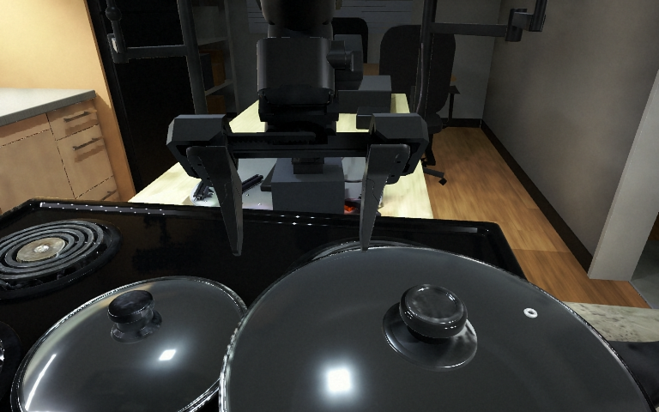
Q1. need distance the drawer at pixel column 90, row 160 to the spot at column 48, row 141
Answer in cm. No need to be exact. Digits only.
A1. 25

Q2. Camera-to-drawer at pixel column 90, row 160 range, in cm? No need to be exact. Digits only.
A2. 188

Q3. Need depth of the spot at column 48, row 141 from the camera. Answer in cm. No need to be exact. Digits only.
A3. 164

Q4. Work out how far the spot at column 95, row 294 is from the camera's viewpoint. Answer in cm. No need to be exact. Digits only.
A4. 45

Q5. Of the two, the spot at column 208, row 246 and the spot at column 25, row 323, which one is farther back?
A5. spot at column 208, row 246

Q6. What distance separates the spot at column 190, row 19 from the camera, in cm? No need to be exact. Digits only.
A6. 99

